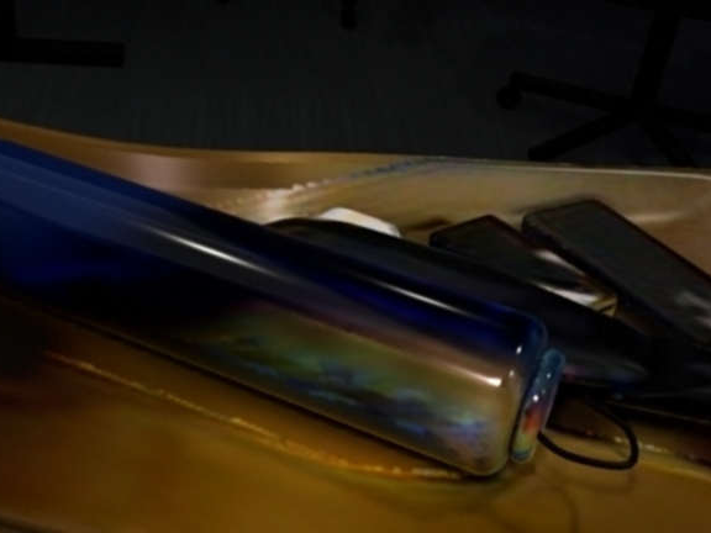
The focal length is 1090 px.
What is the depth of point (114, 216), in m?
0.619
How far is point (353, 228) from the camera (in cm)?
70.4
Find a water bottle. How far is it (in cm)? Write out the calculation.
Location: (157, 258)
Edges: (265, 392), (315, 243)
Apparent size = √((315 - 265)² + (392 - 243)²) = 157 px
True size ≈ 8.7 cm
Distance from the camera = focal length × true size / apparent size = 1090 × 8.7 / 157 = 60.4 cm
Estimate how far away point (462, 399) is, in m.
0.543
